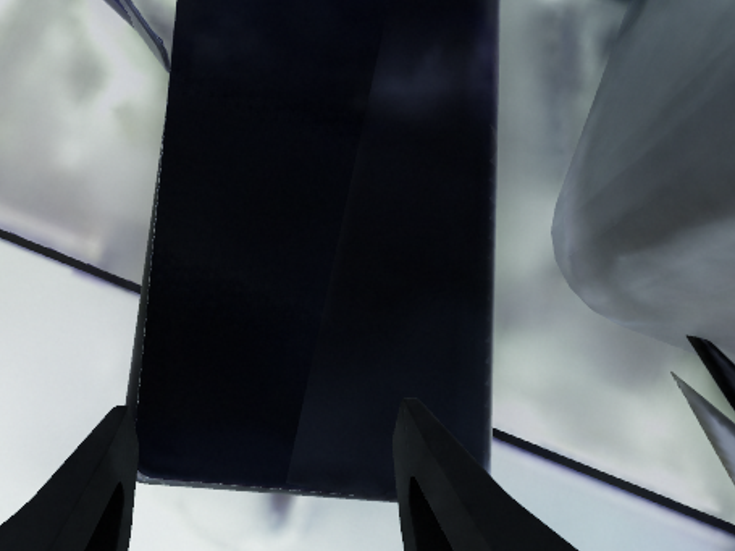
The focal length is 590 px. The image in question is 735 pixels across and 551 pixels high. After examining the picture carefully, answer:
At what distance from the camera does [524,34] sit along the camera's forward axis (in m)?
0.191

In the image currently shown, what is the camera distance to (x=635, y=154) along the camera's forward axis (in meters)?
0.136

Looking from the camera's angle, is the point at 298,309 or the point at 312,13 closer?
the point at 298,309

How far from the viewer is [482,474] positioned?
0.090 m

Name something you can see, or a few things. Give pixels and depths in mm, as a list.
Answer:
- black smartphone (307, 180): 155 mm

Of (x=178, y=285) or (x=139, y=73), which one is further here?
(x=139, y=73)

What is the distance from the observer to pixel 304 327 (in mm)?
142

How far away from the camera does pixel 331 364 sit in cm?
14.0

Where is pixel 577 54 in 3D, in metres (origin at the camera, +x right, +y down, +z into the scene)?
(0.055, -0.059, 0.191)

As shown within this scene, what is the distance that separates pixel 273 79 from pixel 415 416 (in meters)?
0.100

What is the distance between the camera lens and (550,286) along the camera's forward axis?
0.548 ft

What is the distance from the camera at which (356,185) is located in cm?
15.6

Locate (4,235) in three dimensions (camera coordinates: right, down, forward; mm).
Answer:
(-100, -11, 150)

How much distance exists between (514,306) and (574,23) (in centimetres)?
8.6

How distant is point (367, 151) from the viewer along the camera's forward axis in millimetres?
160

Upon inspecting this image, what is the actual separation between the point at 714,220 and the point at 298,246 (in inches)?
3.26

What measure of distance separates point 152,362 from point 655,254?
0.365 ft
